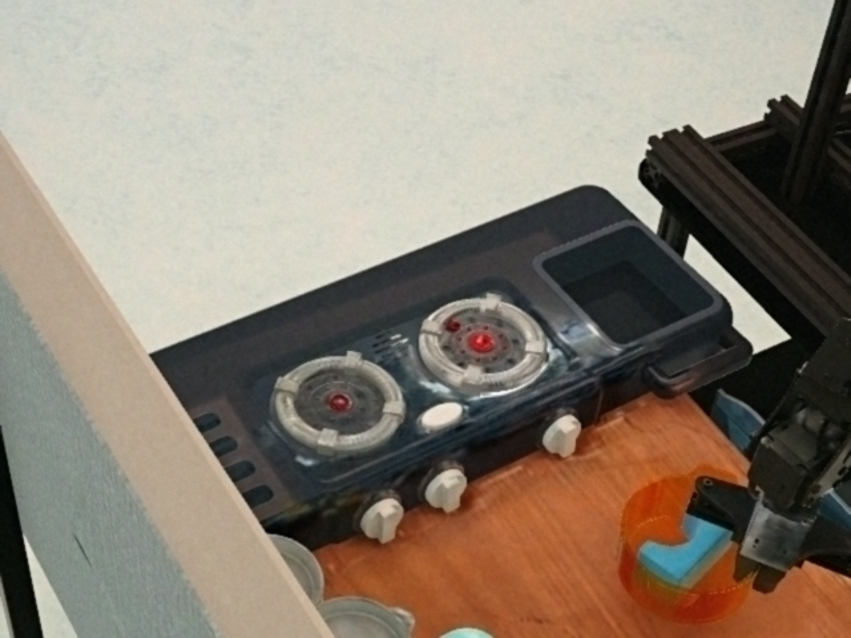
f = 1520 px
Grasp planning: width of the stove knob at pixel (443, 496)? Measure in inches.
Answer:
roughly 1.1 inches
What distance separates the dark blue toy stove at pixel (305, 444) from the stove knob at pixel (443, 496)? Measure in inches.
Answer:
roughly 3.7 inches
